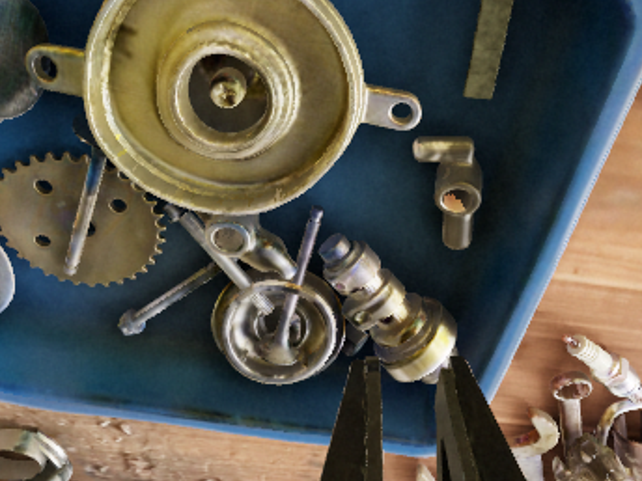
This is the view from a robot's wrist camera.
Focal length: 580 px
What's the range from the camera to point (374, 474)?
A. 8.9cm B. 4.8cm
A

So how far is the camshaft @ (407, 327) from point (549, 416)?
A. 15.2cm B. 7.3cm C. 10.5cm
C

What's the z-distance of the camshaft @ (407, 327) from the camera?
A. 20.0cm B. 12.9cm
A

Can you measure point (62, 178) to point (62, 381)?
A. 13.1cm B. 4.4cm C. 7.6cm D. 22.4cm
C

